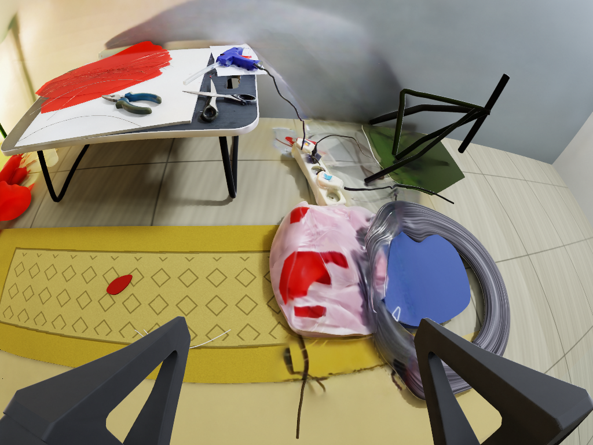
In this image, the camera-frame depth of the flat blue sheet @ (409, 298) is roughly 55.3 centimeters.
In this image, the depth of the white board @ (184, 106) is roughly 45.3 centimeters.
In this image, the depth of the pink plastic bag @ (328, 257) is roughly 52.3 centimeters.
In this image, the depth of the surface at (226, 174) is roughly 59.4 centimeters.
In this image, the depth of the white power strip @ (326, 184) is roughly 68.1 centimeters.
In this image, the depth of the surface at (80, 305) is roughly 43.5 centimeters.
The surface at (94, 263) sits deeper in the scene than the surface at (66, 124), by 11.0 centimeters.
